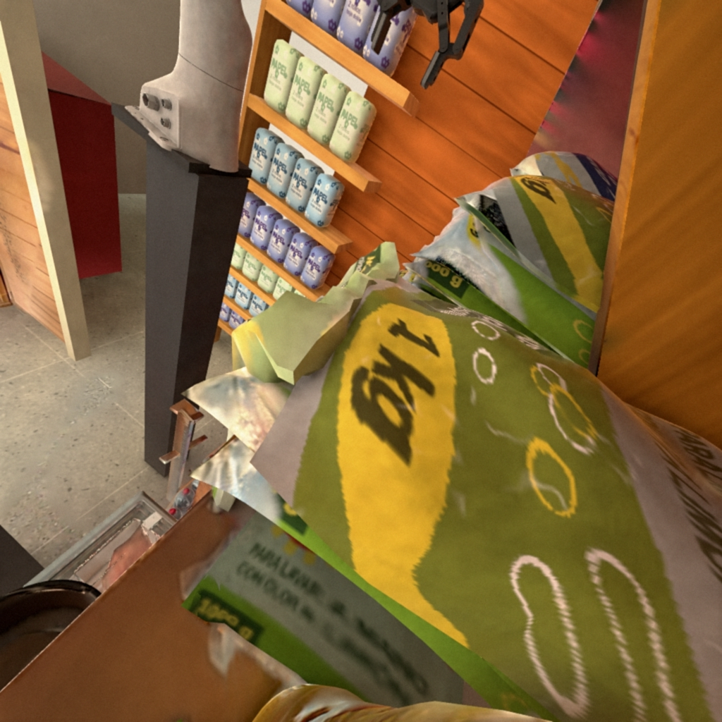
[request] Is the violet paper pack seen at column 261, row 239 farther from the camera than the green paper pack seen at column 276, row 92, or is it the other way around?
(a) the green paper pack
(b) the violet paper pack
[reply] b
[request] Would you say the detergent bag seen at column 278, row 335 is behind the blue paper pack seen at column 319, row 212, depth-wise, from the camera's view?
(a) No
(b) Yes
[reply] a
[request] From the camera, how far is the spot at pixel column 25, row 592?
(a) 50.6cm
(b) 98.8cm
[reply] a
